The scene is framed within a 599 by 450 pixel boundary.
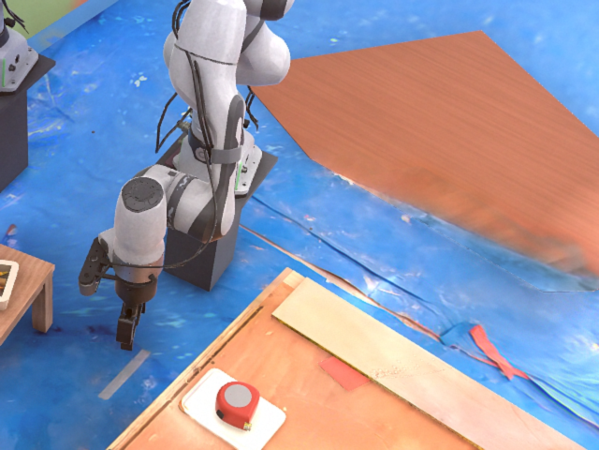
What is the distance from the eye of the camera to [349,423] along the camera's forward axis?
1.95 m

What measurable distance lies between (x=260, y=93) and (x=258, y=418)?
56.68 inches

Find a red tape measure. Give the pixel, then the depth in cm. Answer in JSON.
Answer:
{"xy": [240, 396], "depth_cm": 188.2}

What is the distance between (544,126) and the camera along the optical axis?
3.26 meters

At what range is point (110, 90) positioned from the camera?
119.29 inches

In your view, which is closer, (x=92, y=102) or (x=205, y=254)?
(x=205, y=254)

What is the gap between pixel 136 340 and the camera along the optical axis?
2.41m

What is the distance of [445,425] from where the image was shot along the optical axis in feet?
6.46

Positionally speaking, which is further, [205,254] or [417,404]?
[205,254]

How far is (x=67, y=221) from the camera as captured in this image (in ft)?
8.66

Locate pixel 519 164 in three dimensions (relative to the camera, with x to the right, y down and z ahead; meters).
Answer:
(0.663, -0.182, 3.107)

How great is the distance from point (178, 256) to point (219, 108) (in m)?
0.86

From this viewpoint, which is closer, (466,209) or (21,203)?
(21,203)

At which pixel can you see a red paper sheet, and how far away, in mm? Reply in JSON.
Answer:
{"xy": [339, 374], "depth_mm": 2021}

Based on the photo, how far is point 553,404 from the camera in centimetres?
248.7

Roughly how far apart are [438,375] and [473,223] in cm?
91.5

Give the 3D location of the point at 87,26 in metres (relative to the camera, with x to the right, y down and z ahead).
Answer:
(-0.662, -0.618, 3.226)

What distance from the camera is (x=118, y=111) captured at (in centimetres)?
297.2

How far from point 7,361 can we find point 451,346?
1.06m

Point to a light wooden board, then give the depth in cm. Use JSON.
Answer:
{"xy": [333, 316], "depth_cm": 211.2}
